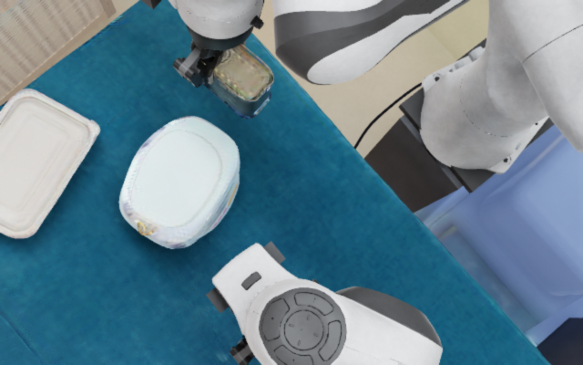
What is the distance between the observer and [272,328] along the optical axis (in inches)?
21.52

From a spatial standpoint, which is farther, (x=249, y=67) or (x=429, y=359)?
(x=249, y=67)

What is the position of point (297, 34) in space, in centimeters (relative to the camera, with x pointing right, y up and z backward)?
(0.5, 11.9, -54.2)

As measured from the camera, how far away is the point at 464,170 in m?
1.015

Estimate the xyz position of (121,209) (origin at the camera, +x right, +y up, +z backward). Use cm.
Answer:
(-22.5, -3.6, -89.6)

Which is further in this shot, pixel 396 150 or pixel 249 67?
pixel 396 150

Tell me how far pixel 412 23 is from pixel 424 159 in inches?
21.59

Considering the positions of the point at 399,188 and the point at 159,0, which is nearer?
the point at 159,0

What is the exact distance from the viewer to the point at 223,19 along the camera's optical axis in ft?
2.063

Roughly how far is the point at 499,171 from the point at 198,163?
0.453m

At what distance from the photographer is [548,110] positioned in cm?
70.5

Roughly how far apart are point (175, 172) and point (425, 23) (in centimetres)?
44.9

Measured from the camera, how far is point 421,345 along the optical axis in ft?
1.916

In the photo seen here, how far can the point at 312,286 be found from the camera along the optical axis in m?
0.558

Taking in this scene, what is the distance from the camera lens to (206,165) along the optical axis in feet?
2.932

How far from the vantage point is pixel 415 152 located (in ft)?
3.513

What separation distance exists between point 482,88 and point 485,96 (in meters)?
0.010
